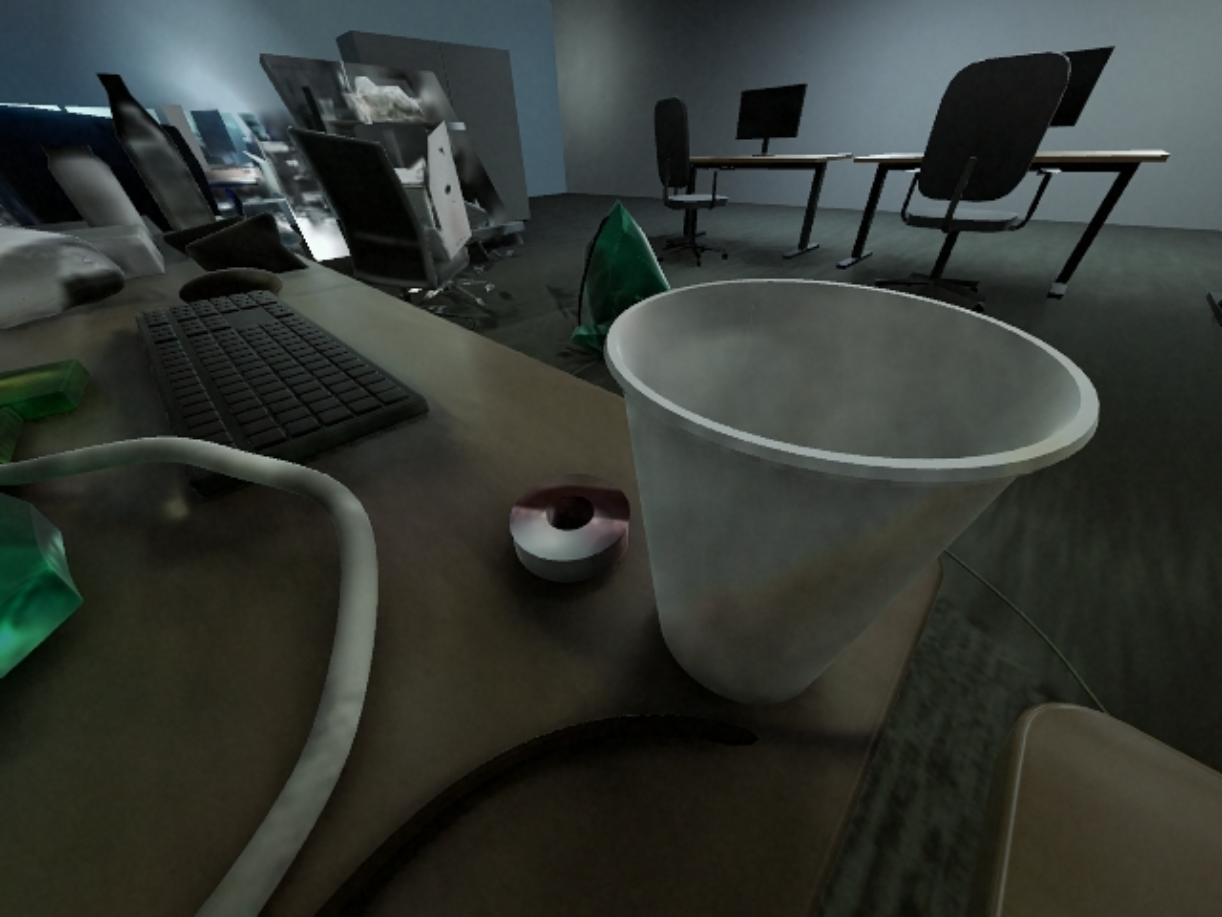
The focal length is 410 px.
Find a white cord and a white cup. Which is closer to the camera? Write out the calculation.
White cord: pixel (325, 742), depth ≈ 11.5 cm
White cup: pixel (810, 436), depth ≈ 13.6 cm
Comparison: 11.5 < 13.6
Answer: white cord
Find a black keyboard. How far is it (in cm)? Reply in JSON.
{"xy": [230, 358], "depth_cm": 34.5}
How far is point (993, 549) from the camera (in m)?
1.039
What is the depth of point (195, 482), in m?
0.215
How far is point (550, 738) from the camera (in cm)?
12.2
